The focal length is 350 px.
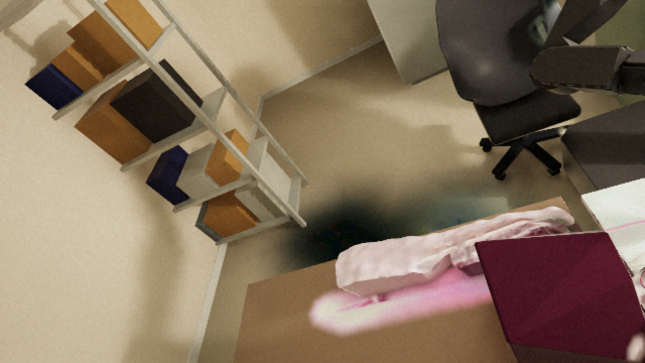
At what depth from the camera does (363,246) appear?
1.04 metres

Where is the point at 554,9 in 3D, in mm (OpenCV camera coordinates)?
(937, -693, 1431)

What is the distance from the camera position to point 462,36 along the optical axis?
1633 millimetres

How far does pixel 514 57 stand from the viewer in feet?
5.42

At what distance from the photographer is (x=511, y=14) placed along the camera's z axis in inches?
61.76

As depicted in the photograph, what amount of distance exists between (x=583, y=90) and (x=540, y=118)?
744mm

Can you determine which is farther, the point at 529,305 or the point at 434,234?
the point at 434,234

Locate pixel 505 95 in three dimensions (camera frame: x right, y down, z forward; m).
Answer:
(0.826, -0.389, 1.602)

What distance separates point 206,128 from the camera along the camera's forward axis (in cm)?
185.5

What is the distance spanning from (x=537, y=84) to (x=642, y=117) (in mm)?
997

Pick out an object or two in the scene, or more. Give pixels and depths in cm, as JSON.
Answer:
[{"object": "pale lumpy package", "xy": [411, 252], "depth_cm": 96.7}]

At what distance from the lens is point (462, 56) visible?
1657 mm

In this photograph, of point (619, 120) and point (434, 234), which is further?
point (619, 120)

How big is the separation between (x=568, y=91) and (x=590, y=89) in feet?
0.28

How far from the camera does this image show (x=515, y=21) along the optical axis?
1.58 meters

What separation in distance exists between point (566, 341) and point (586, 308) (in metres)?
0.07

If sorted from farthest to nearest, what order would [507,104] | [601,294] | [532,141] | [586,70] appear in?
[532,141] → [507,104] → [586,70] → [601,294]

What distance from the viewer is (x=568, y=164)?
5.211ft
